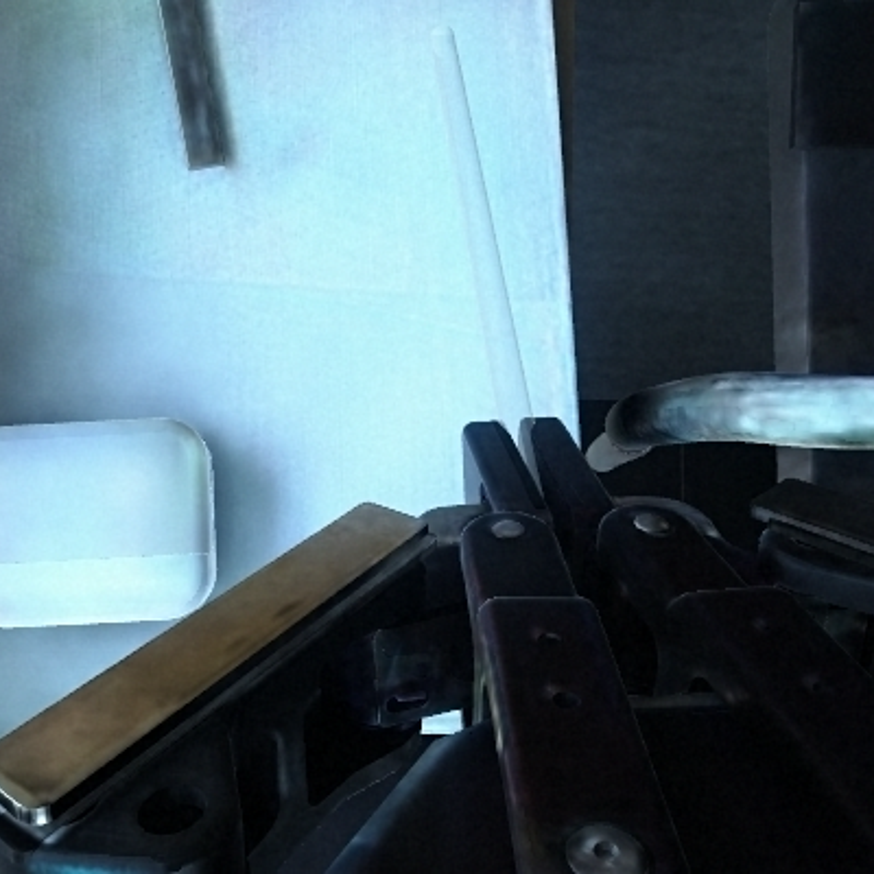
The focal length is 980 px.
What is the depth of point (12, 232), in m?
0.238
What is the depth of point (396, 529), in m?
0.118
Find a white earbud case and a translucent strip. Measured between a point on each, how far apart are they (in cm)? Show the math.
White earbud case: at (103, 503), depth ~ 20.6 cm
Translucent strip: at (514, 420), depth ~ 15.9 cm
Gap in the image plane ~ 7.9 cm
Depth gap = 20.6 - 15.9 = 4.7 cm
Total distance = sqrt(gap in the image plane**2 + depth gap**2) = sqrt(7.9**2 + 4.7**2) = 9.2 cm
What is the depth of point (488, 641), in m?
0.096
